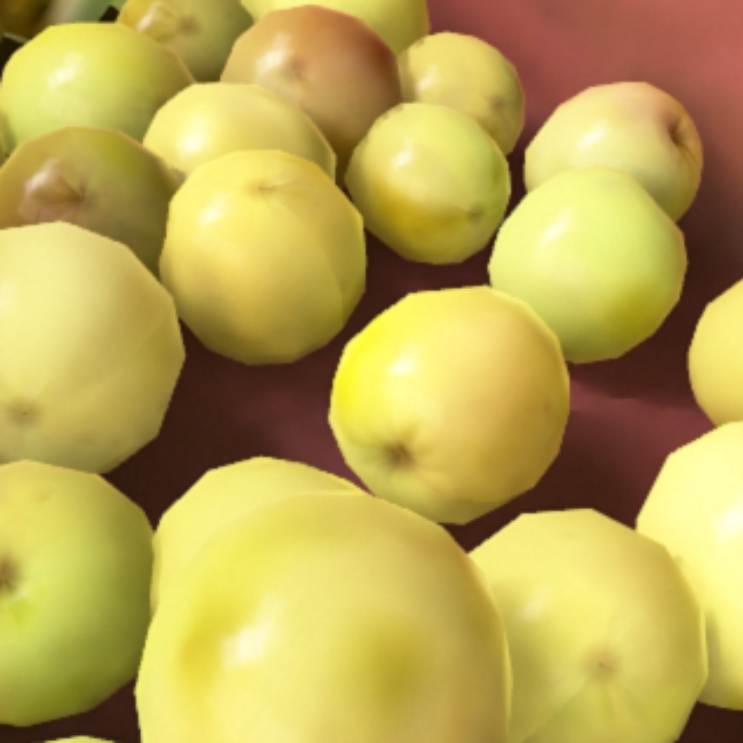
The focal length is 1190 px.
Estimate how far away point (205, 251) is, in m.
0.171
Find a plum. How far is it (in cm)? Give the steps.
Pixel: (350, 694)
Endpoints: (143, 656), (508, 656)
Apparent size = 508 - 143 = 365 px
Physical size ~ 3.2 cm
Distance = focal length * physical size / apparent size = 1190 * 3.2 / 365 = 10.4 cm
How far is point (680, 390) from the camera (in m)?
0.206
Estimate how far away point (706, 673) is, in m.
0.137
